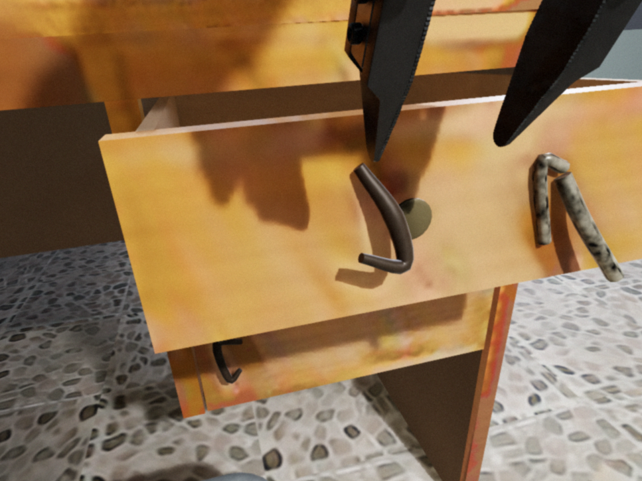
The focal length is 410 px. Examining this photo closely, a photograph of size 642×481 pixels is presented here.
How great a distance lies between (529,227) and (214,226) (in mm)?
171

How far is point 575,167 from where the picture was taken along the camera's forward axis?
0.228 meters

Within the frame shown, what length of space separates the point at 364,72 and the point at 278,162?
0.074 meters

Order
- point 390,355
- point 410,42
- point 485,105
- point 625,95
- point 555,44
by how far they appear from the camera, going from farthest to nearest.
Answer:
point 390,355, point 625,95, point 485,105, point 555,44, point 410,42

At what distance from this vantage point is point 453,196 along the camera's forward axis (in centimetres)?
21.3

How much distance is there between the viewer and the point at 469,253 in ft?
0.756

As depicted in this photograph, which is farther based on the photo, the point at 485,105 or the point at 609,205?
the point at 609,205

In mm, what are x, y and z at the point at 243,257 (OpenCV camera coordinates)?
(-37, 8, 192)

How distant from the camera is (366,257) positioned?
0.188m

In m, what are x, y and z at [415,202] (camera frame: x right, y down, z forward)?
(0.046, -0.018, 0.205)

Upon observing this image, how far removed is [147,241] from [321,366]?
336mm

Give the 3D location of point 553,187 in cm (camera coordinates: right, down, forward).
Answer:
(12.3, -2.8, 22.9)

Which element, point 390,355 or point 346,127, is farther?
point 390,355

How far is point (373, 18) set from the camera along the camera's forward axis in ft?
0.338

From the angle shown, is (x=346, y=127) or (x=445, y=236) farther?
(x=445, y=236)

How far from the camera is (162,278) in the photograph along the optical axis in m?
0.184

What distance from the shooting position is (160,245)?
7.00 inches

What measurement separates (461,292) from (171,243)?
16.2 cm

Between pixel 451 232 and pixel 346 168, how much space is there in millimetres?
71

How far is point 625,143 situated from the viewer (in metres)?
0.232

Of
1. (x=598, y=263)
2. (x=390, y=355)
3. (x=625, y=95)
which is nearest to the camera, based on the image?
(x=625, y=95)

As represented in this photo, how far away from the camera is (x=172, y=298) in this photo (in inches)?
7.44

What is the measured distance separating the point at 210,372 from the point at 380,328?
19.5 centimetres
